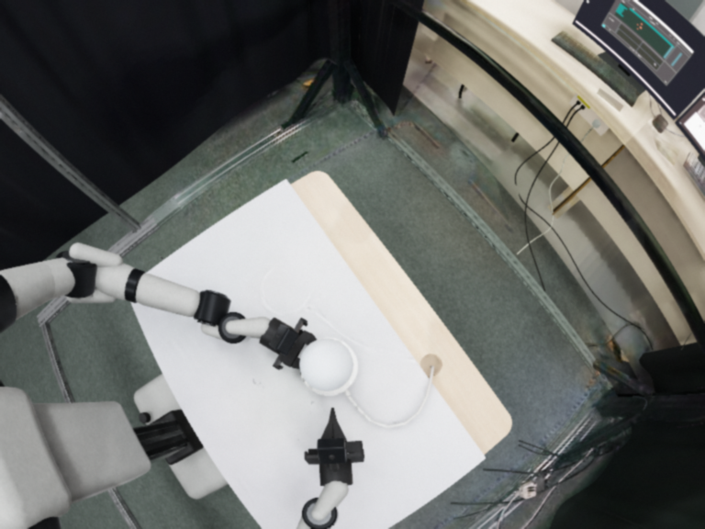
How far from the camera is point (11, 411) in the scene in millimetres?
272

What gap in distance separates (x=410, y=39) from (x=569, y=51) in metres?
0.614

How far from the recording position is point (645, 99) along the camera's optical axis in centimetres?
89.6

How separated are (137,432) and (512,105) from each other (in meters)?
1.851

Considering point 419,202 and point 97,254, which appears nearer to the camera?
point 97,254

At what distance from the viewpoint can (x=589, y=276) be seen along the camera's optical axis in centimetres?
142.1

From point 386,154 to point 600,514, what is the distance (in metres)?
1.861

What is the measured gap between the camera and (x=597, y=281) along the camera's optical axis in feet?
4.640

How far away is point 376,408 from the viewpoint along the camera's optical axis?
26.56 inches

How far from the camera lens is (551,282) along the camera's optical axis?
4.635 feet

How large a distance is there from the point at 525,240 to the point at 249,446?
1.409 m

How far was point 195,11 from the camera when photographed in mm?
1031

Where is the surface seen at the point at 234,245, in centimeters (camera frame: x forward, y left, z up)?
(78.0, 27.6, 4.4)

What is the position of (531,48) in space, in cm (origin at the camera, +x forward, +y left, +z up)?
(93.1, -62.5, 75.3)

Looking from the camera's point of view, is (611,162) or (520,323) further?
(520,323)

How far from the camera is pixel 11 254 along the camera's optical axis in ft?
3.978

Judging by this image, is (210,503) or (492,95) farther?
(492,95)
